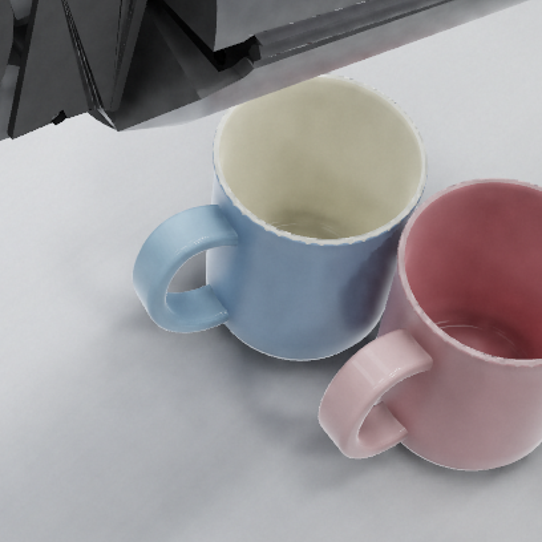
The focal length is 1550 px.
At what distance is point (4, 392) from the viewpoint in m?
0.620

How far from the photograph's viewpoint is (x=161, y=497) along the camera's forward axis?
1.974 feet

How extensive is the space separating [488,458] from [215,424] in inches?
4.25

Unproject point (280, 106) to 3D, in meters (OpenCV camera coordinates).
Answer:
(0.004, -0.064, 0.609)

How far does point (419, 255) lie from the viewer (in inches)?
23.51

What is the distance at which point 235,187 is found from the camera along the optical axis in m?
0.634

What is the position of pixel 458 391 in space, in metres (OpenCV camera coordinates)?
(0.068, 0.043, 0.562)

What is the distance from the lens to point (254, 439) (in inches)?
24.37

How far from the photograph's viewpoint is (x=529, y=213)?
589 millimetres

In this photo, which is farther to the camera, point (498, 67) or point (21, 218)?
point (498, 67)

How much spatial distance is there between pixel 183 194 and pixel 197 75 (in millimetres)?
394

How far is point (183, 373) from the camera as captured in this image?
2.075 feet

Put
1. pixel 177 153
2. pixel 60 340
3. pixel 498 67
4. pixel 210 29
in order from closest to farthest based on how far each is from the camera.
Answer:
pixel 210 29 < pixel 60 340 < pixel 177 153 < pixel 498 67

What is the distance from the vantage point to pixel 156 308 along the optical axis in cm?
59.1

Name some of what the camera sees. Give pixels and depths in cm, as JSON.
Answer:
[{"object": "pink mug", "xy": [476, 269], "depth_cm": 62.5}, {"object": "light blue mug", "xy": [355, 149], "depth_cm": 62.7}]

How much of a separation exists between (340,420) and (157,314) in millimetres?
86

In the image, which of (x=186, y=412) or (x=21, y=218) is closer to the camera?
(x=186, y=412)

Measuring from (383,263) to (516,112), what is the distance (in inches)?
6.61
